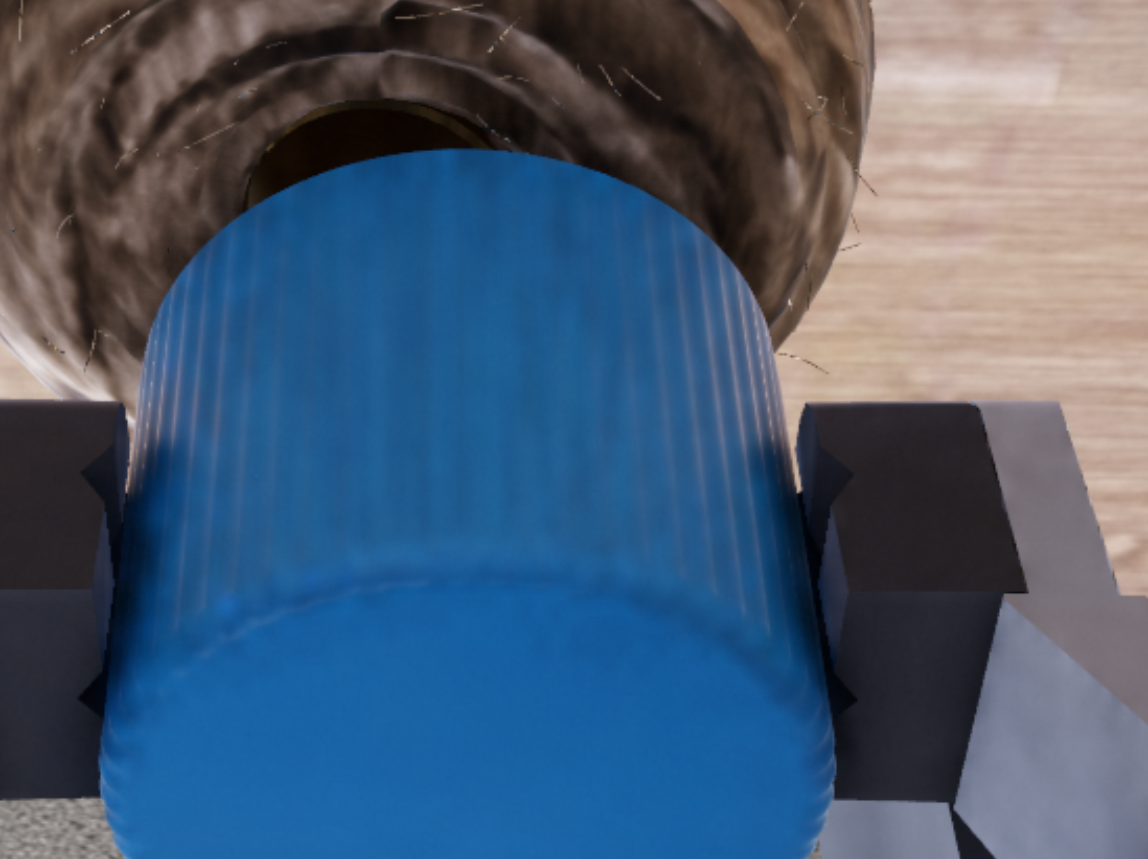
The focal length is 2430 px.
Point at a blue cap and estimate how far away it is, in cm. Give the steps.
Pixel: (567, 565)
Opposite edges: (119, 574), (809, 574)
Apparent span = 809 − 119 = 690 px
Actual span ≈ 3.8 cm
Depth = focal length × actual span / apparent span = 2430 × 3.8 / 690 = 13.4 cm
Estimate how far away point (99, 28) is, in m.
0.15
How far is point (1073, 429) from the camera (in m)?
0.32
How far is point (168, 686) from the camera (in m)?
0.13
